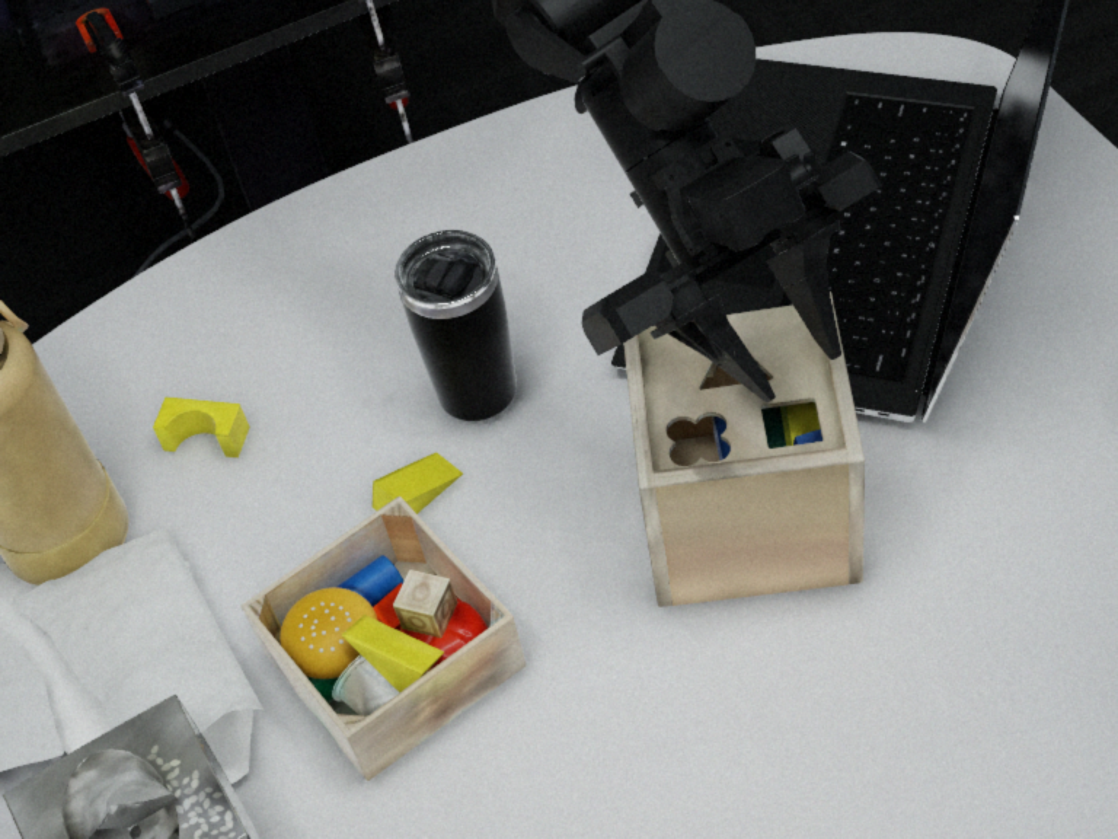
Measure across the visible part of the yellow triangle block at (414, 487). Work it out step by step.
True size ≈ 6.7 cm
Edge pixels: (372, 507), (456, 468)
Apparent size = √((456 − 372)² + (507 − 468)²) = 93 px
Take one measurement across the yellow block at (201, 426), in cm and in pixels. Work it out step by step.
True size ≈ 6.9 cm
Edge pixels: (154, 422), (248, 431)
Apparent size = √((248 − 154)² + (431 − 422)²) = 94 px
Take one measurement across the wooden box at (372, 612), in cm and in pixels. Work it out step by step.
True size ≈ 14.4 cm
Edge pixels: (324, 547), (451, 720)
Apparent size = √((451 − 324)² + (720 − 547)²) = 215 px
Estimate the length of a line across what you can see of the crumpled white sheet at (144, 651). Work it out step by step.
True size ≈ 9.5 cm
Edge pixels: (83, 684), (212, 615)
Apparent size = √((212 − 83)² + (684 − 615)²) = 146 px
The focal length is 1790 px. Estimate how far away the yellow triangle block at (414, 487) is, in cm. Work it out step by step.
Distance = focal length × true size / apparent size = 1790 × 6.7 / 93 = 129.0 cm
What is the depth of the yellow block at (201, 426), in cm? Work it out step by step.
Distance = focal length × true size / apparent size = 1790 × 6.9 / 94 = 131.4 cm
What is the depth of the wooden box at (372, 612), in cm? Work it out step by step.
Distance = focal length × true size / apparent size = 1790 × 14.4 / 215 = 119.9 cm
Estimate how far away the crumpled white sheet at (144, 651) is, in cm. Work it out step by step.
Distance = focal length × true size / apparent size = 1790 × 9.5 / 146 = 116.5 cm
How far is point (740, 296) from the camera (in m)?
1.354
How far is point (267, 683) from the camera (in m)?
1.220
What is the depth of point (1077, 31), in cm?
250.6
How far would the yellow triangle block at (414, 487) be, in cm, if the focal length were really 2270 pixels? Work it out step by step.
Distance = focal length × true size / apparent size = 2270 × 6.7 / 93 = 163.5 cm
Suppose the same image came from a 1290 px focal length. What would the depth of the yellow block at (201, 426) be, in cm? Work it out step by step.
Distance = focal length × true size / apparent size = 1290 × 6.9 / 94 = 94.7 cm
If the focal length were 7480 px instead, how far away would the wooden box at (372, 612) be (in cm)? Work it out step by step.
Distance = focal length × true size / apparent size = 7480 × 14.4 / 215 = 501.0 cm
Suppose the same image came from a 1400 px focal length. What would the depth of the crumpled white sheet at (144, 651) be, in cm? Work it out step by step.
Distance = focal length × true size / apparent size = 1400 × 9.5 / 146 = 91.1 cm
